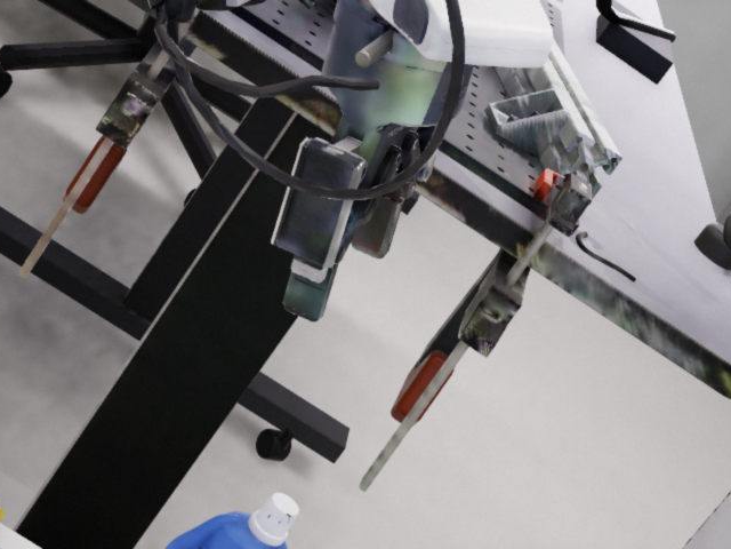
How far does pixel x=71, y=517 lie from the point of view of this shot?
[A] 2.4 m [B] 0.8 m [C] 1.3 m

[C]

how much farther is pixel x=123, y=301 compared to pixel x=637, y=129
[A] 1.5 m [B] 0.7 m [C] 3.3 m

[B]

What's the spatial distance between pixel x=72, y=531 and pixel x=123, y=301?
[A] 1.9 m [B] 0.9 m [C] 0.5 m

[B]

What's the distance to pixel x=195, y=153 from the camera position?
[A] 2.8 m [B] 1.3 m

[A]

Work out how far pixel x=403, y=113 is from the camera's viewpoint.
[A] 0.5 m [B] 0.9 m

[B]

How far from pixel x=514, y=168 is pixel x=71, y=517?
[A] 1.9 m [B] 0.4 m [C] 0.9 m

[B]

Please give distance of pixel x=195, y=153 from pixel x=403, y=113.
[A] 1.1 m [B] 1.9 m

[B]

